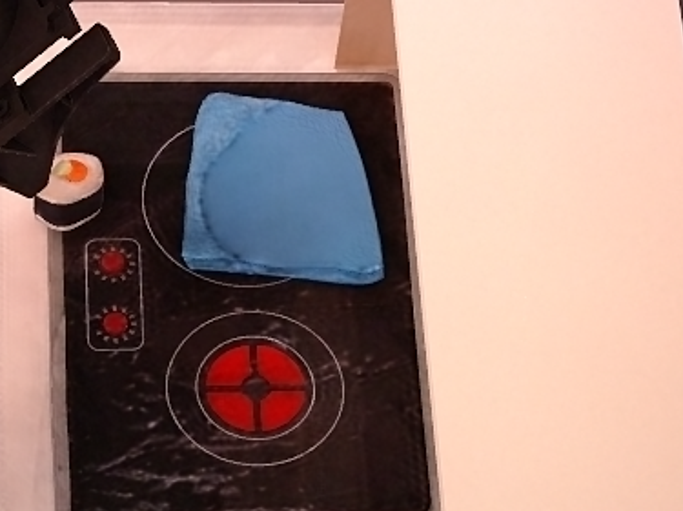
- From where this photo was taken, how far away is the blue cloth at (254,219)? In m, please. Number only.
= 1.72
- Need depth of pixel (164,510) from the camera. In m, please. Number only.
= 1.63
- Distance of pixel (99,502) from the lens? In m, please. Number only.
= 1.63
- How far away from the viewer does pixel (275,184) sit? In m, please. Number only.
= 1.73
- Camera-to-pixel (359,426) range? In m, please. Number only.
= 1.67
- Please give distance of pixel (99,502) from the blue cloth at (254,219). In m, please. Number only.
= 0.18
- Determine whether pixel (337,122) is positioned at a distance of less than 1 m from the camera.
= no
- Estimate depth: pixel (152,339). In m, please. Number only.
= 1.69
